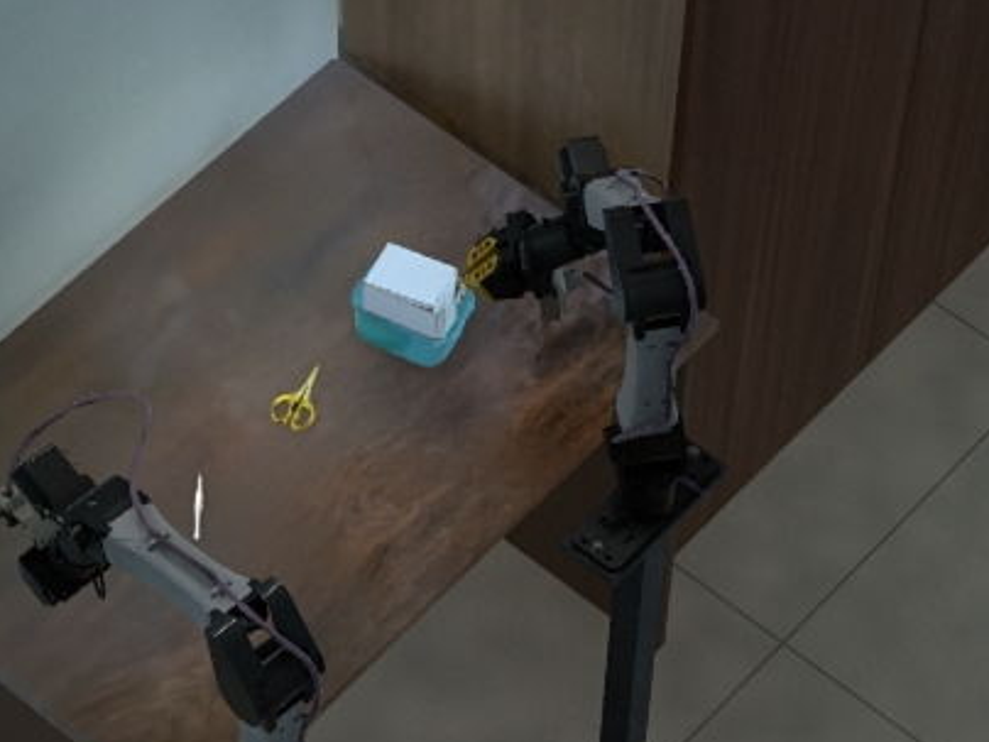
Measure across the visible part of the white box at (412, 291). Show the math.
True size ≈ 8.3 cm
Endpoints: (400, 322), (426, 257)
Size in the image = √((426 - 400)² + (322 - 257)²) = 70 px
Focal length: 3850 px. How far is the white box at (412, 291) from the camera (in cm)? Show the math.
Distance = focal length · true size / size in the image = 3850 · 8.3 / 70 = 456.5 cm
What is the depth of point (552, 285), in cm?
446.5
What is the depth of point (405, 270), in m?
4.52
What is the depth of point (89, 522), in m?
3.90
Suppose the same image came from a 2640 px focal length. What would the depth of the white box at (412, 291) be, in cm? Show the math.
Distance = focal length · true size / size in the image = 2640 · 8.3 / 70 = 313.0 cm
